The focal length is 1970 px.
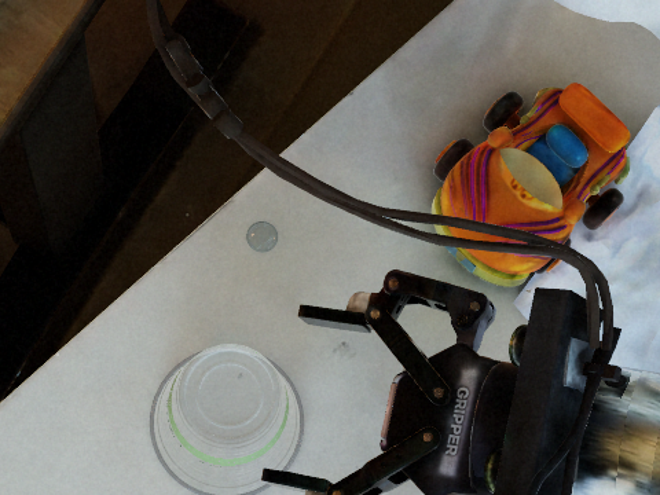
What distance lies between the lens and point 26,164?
1755 mm

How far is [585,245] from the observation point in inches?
46.58

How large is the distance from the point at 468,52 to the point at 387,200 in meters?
0.108

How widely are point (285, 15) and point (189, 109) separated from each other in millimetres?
209

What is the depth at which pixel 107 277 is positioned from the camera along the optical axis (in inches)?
89.22

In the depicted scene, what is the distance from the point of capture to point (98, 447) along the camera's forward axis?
1147 millimetres

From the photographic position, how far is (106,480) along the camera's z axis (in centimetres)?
114.3

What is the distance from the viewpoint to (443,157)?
117.2cm

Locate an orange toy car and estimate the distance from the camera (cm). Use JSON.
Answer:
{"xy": [564, 158], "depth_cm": 115.4}

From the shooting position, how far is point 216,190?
2.298 meters

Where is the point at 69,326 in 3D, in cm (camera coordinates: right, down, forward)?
(-29.7, 9.0, 225.0)

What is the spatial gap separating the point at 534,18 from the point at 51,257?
987mm

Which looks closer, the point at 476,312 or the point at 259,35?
the point at 476,312

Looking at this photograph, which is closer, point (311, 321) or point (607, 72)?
point (311, 321)

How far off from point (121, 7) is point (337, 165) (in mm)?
1198

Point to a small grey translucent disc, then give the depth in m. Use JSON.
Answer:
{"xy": [264, 235], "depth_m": 1.173}

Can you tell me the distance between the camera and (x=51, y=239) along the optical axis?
6.678 ft

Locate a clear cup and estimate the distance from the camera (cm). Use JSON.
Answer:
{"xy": [241, 446], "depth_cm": 105.1}

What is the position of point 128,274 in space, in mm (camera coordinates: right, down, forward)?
(-232, 31, 2268)

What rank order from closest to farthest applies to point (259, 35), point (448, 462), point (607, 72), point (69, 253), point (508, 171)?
point (448, 462), point (508, 171), point (607, 72), point (69, 253), point (259, 35)
